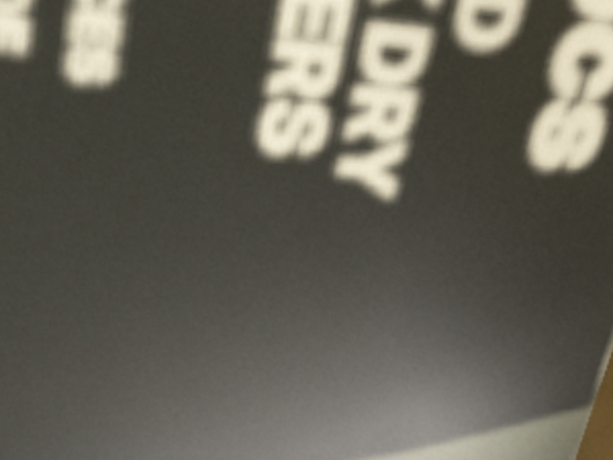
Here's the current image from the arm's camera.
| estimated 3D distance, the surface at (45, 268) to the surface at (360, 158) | 3 cm |
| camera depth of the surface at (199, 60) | 9 cm |
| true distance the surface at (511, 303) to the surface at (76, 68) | 5 cm |
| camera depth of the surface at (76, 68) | 8 cm |
